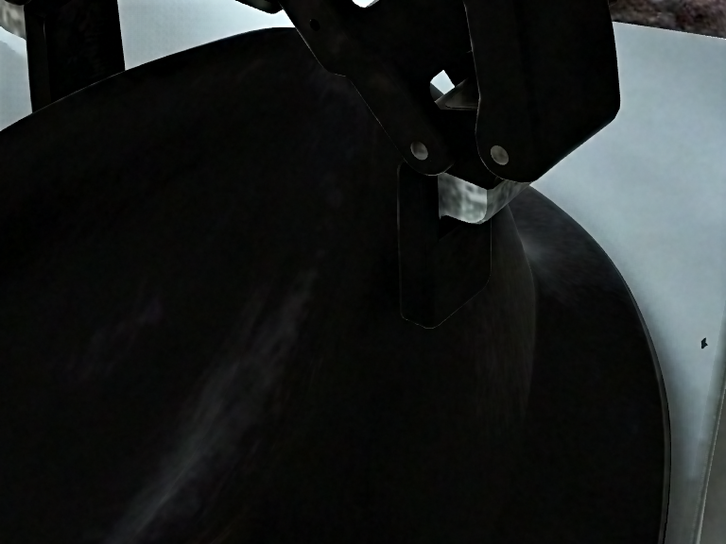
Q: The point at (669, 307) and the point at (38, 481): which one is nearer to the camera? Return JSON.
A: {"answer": "point at (38, 481)"}
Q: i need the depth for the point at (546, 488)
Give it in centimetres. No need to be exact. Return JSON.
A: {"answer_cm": 65}
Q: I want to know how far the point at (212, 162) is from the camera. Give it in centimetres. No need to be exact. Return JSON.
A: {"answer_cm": 59}
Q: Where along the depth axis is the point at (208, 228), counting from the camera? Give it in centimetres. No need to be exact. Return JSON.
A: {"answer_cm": 59}
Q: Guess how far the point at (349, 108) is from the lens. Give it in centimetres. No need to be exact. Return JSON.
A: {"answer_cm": 58}
